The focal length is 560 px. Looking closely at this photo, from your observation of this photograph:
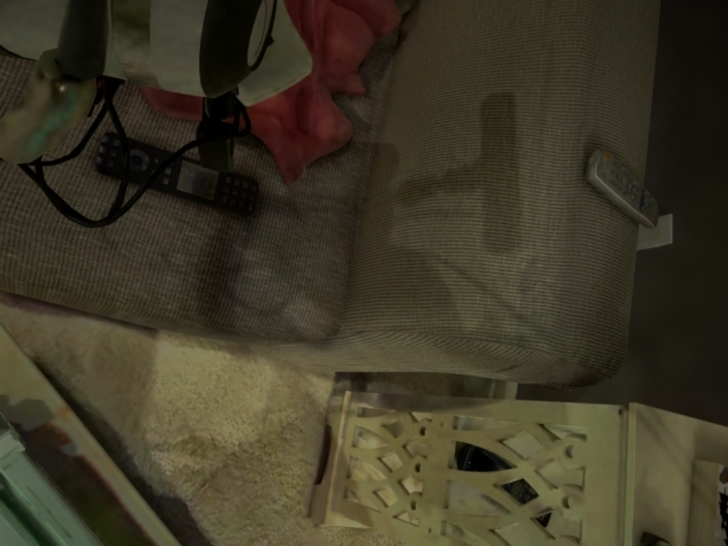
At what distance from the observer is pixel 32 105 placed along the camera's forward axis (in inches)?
4.76

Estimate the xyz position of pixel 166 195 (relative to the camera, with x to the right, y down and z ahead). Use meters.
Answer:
(-0.254, -0.099, 0.718)

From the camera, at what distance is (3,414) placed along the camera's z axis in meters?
0.340

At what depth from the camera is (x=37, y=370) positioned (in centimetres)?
35.2

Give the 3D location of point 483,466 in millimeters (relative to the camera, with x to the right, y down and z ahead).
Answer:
(195, 315, 914)

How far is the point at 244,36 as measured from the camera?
314 millimetres

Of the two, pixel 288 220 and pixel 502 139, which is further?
pixel 288 220

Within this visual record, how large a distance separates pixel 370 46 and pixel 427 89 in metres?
0.136

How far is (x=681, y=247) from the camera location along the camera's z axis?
3.914 ft

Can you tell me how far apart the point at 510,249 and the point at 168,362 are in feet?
2.331

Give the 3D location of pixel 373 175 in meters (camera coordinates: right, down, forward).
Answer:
(0.015, -0.153, 0.882)

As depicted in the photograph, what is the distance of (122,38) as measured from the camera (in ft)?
0.982

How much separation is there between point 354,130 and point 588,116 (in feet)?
1.130

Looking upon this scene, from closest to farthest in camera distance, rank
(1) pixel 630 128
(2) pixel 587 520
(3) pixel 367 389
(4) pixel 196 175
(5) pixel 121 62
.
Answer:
(5) pixel 121 62, (2) pixel 587 520, (4) pixel 196 175, (1) pixel 630 128, (3) pixel 367 389

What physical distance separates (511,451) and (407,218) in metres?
0.352

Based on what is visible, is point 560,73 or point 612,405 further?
point 560,73

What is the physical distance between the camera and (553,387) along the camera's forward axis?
32.53 inches

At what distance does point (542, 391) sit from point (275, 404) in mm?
660

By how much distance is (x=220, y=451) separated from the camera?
1.109 m

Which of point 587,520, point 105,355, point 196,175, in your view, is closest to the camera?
point 587,520

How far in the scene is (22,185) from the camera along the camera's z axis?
2.085 ft

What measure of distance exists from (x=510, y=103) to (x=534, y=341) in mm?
319

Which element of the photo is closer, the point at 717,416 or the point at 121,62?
the point at 121,62
